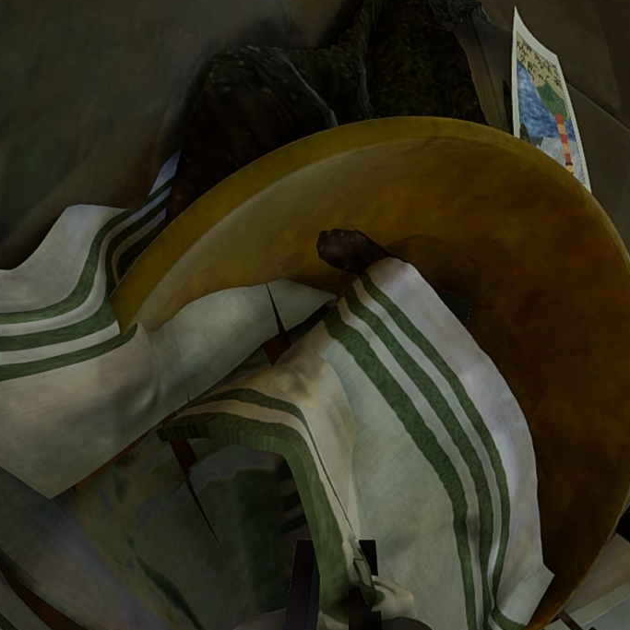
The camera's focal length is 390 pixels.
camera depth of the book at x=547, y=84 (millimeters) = 219
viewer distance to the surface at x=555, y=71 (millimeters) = 231
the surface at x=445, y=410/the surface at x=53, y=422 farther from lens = surface at x=445, y=410
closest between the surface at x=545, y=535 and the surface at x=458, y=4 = surface at x=545, y=535
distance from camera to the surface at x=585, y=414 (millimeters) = 197
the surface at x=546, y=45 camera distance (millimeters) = 284
